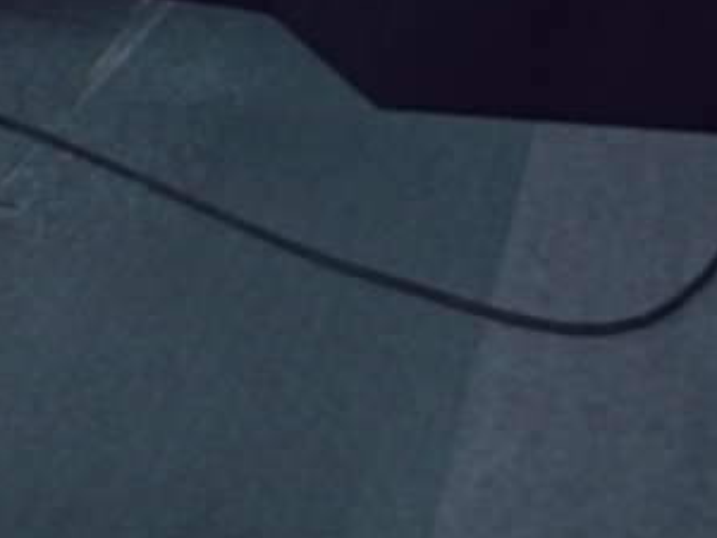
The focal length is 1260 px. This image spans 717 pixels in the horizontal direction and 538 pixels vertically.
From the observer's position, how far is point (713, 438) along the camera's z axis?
3.819ft

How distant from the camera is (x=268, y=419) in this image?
1.149m

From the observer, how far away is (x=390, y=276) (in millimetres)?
1312

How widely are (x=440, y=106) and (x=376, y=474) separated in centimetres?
64.5

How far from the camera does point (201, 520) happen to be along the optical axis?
1.048 m

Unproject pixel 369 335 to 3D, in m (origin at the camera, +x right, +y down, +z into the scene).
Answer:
(0.010, 0.066, 1.254)

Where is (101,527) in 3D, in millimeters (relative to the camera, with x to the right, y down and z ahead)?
(-213, 213, 1035)

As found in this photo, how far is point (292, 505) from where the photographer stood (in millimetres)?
1067

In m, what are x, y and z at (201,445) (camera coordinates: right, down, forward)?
(-0.140, 0.157, 1.117)

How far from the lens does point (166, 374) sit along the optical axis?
119.1 cm

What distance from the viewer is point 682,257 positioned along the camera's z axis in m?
1.392

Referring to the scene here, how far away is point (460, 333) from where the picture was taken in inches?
49.80

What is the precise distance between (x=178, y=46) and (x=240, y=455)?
0.802 metres

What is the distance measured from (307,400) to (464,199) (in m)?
0.392

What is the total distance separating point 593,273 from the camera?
1358 millimetres
